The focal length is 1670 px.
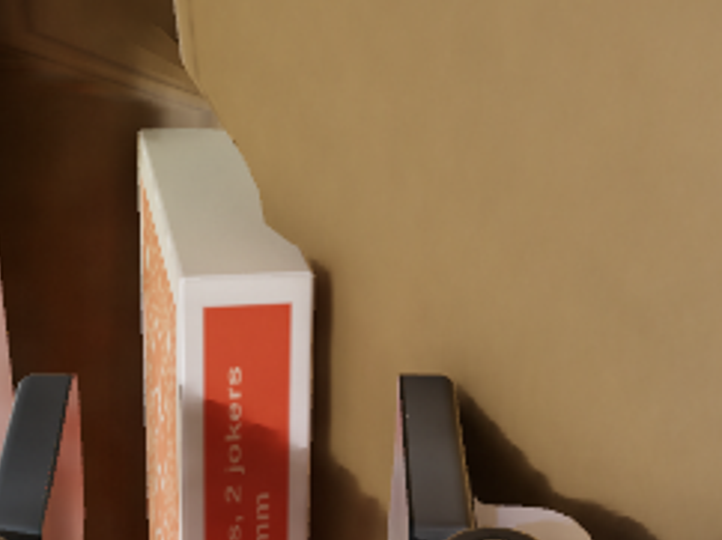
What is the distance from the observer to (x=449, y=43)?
193mm

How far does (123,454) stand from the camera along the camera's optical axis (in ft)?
0.947

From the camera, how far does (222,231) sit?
8.92 inches

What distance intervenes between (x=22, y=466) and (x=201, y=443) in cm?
4.3

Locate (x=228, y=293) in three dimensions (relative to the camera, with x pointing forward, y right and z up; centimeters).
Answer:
(21.2, -1.7, -0.3)

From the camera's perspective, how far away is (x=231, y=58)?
8.87 inches

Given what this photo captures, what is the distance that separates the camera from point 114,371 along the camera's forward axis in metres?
0.285

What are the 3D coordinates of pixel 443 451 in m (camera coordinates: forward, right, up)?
(0.184, 0.009, -0.020)

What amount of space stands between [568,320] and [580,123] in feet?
0.072

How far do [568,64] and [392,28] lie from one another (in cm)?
2.7

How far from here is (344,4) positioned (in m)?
0.205

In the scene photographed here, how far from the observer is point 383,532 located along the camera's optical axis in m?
0.220

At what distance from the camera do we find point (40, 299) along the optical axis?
0.936ft

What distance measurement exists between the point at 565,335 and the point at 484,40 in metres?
0.034

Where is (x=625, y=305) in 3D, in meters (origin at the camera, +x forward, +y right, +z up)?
(0.181, 0.028, -0.004)

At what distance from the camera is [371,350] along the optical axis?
0.214 m

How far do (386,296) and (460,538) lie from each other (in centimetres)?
5.1
